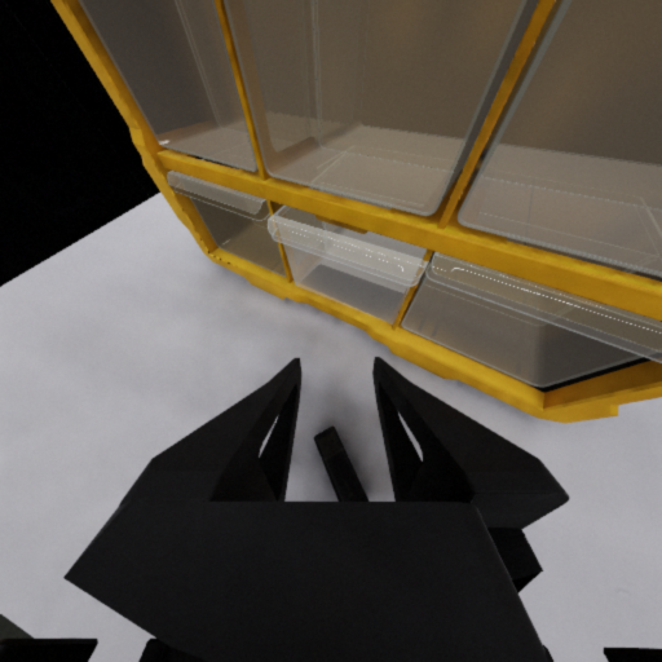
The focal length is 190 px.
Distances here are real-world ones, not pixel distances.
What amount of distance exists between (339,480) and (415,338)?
12.5cm

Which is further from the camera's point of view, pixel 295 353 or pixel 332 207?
pixel 295 353

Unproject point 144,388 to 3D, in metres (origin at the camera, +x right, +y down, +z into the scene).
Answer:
(-0.169, 0.052, 0.176)

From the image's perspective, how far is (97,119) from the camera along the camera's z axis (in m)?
0.82

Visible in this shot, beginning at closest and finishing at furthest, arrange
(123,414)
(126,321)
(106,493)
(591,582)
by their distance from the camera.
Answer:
(591,582), (106,493), (123,414), (126,321)

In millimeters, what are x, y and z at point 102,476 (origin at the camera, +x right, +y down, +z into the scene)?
(-166, 106, 142)

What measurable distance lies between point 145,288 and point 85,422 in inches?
6.14

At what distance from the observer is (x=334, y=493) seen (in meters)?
0.14

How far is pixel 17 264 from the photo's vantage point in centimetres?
74.5

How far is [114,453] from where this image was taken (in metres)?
0.15

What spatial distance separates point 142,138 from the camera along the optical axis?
6.20 inches

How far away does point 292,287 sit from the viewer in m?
0.21

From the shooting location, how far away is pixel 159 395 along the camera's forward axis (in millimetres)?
173

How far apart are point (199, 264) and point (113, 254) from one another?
0.14 metres

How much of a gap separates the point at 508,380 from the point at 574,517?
3.49 inches

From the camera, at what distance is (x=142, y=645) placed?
0.335 feet

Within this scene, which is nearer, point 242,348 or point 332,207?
point 332,207
